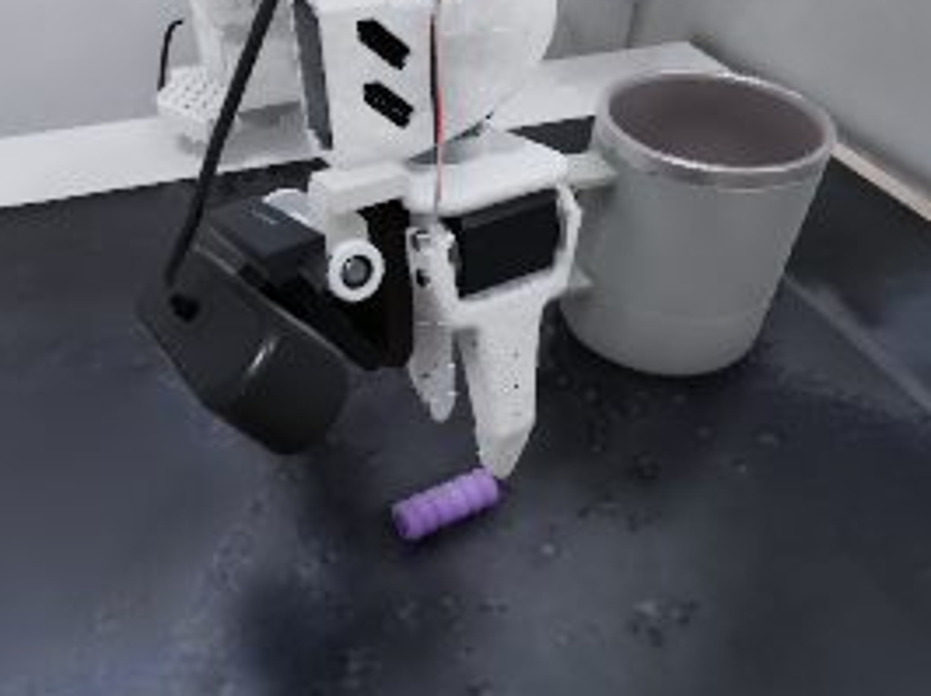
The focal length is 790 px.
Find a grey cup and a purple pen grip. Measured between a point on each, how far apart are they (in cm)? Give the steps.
Grey cup: pixel (663, 211), depth ≈ 29.4 cm
Purple pen grip: pixel (463, 491), depth ≈ 28.3 cm
Gap in the image plane ≈ 12.7 cm
Depth gap = 29.4 − 28.3 = 1.1 cm
Total distance = √(gap in the image plane² + depth gap²) = √(12.7² + 1.1²) = 12.7 cm
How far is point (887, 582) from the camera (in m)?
0.270
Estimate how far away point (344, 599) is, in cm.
26.7
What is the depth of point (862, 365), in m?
0.348
